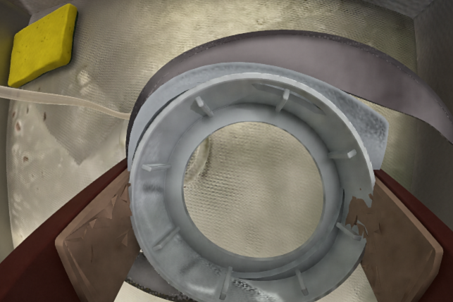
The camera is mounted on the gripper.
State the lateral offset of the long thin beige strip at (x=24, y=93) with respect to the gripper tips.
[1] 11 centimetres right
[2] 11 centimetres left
2
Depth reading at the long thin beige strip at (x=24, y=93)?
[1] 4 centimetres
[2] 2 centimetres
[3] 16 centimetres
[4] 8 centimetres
4
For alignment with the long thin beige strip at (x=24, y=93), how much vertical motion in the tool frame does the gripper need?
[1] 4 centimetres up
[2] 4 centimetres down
1
